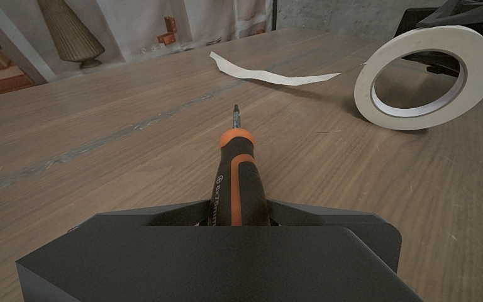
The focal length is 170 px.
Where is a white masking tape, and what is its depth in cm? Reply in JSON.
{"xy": [444, 39], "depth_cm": 17.0}
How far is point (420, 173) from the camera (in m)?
0.19
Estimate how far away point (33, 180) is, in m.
0.18
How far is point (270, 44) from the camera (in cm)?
55.1
